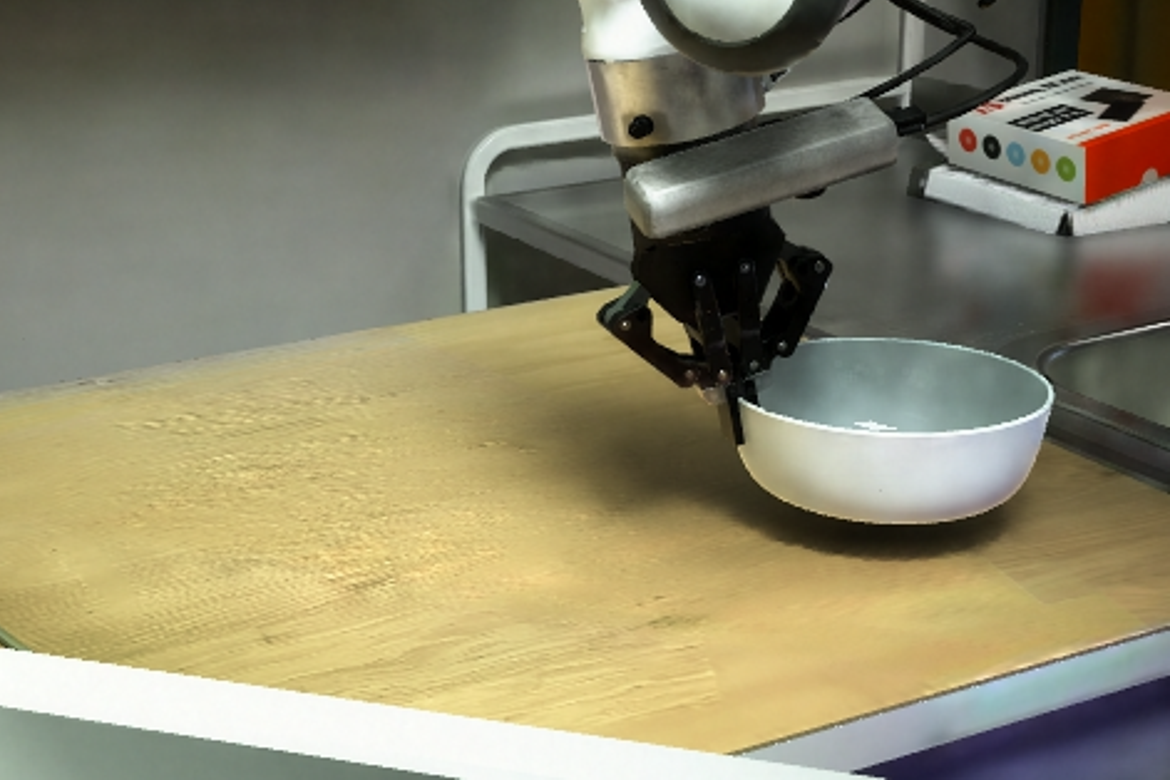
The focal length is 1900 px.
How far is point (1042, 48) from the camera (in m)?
2.19
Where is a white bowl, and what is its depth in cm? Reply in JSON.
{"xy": [912, 423], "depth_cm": 112.7}
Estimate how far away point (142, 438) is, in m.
1.24
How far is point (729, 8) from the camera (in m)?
0.82
